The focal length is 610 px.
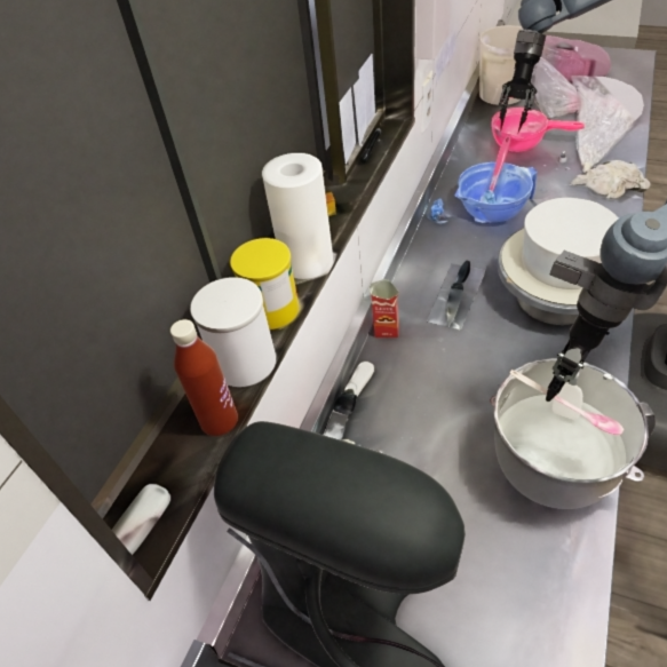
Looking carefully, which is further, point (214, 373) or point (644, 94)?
point (644, 94)

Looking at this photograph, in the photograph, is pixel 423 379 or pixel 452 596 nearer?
pixel 452 596

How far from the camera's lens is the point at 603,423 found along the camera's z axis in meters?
0.98

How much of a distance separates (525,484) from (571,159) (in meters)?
1.20

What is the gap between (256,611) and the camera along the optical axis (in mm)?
1055

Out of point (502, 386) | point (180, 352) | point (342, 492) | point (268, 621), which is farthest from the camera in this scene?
point (502, 386)

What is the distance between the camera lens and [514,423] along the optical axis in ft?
3.88

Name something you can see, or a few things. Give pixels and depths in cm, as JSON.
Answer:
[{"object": "blue mixing bowl", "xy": [473, 183], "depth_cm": 173.9}, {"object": "cake turntable", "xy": [557, 316], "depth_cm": 141.5}, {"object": "paper towel roll", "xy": [307, 225], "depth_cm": 105.9}, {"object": "spoon", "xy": [602, 422], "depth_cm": 98.7}, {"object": "white piping bag", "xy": [601, 108], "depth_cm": 198.2}, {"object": "white handled palette knife", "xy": [364, 373], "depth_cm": 134.4}]

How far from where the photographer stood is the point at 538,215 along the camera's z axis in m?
1.35

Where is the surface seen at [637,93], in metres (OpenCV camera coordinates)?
(1.032, -0.815, 2.057)

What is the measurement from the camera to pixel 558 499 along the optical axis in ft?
3.37

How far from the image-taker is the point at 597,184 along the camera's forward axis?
172.7cm

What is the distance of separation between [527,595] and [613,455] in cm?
29.7

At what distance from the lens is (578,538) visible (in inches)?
42.69

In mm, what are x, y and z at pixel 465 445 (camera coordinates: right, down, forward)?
(264, 225, 1231)

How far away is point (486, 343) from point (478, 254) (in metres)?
0.31

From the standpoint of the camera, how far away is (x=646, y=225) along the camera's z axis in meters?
0.80

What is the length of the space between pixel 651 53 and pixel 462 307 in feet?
5.04
